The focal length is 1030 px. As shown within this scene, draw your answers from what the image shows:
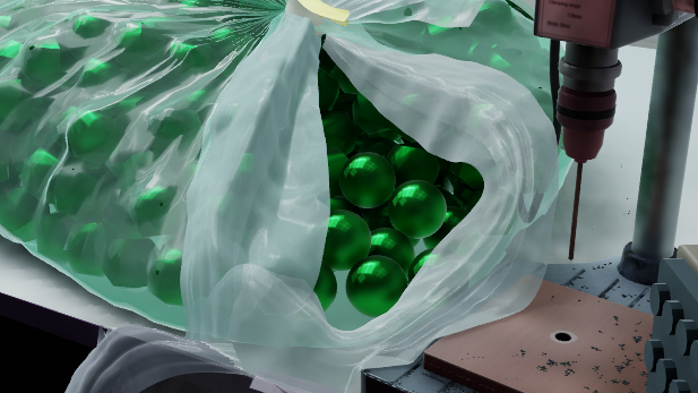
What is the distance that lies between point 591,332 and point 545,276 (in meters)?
0.085

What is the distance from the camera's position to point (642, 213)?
2.034ft

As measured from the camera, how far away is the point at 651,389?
103 millimetres

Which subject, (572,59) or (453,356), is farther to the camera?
(453,356)

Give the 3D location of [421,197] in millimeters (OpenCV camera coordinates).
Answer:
(46, 1, 655)

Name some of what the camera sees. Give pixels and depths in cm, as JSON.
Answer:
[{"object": "green bauble", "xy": [425, 208], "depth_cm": 65.4}]

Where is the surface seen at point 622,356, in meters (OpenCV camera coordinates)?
(0.142, 0.083, 0.532)

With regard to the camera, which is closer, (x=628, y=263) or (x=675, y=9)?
(x=675, y=9)

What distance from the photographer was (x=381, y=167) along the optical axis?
687mm

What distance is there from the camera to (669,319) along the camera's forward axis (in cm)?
9.4

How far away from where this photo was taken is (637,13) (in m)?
0.459

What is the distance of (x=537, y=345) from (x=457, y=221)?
15.5cm

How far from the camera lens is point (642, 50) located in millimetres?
1192

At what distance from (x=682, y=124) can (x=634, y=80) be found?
1.675 ft

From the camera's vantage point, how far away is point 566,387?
0.506m

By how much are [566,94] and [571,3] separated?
0.154ft

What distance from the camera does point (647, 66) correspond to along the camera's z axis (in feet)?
3.716

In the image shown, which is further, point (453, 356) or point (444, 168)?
point (444, 168)
